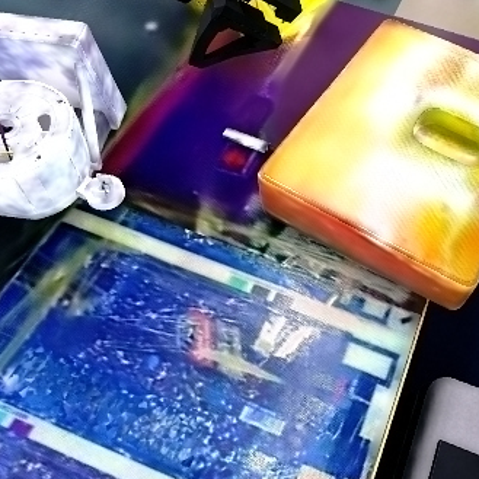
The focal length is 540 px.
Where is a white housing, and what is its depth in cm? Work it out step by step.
Location: (44, 101)
Endpoints: (17, 216), (40, 17)
Size in the image = √((40 - 17)² + (216 - 17)²) = 200 px
Actual size ≈ 19.0 cm
Depth = focal length · actual size / size in the image = 540 · 19.0 / 200 = 51.3 cm
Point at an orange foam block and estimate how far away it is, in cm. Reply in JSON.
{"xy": [430, 131], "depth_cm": 59.9}
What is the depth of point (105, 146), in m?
0.62
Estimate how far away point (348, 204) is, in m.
0.51
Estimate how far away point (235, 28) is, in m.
0.41
